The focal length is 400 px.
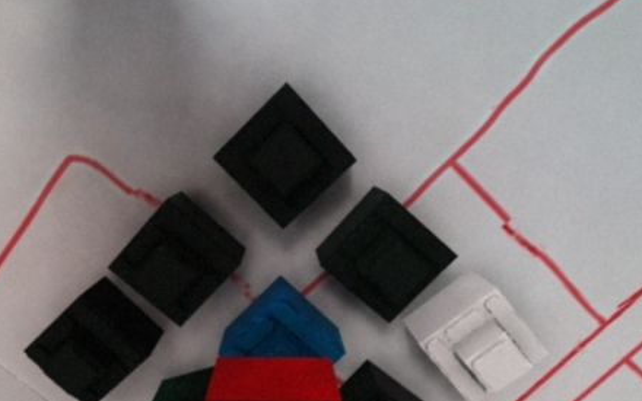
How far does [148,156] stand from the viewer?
14.0cm

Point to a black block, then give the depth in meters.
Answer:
[104, 353], 0.124 meters

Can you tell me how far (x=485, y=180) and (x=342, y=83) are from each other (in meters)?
0.06

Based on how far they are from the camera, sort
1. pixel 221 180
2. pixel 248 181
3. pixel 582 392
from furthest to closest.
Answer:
1. pixel 582 392
2. pixel 221 180
3. pixel 248 181

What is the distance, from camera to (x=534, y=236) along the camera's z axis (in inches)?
6.25

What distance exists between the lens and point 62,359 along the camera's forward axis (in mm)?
116

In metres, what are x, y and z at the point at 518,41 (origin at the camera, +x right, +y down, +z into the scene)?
(0.064, -0.052, 0.148)

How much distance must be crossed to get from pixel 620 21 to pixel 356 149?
0.09m

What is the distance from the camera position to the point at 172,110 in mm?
138

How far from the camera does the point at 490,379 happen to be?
5.16 inches

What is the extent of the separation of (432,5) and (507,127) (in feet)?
0.16

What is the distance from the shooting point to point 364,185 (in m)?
0.15

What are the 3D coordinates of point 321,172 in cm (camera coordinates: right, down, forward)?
(0.0, -0.8, 12.5)

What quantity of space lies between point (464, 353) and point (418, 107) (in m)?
0.08

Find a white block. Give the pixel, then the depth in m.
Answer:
(461, 318), 0.138 m

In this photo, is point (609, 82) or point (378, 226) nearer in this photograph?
point (378, 226)

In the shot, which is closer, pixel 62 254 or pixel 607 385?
pixel 62 254

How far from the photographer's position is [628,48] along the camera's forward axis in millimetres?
152

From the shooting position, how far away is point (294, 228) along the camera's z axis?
0.15 meters
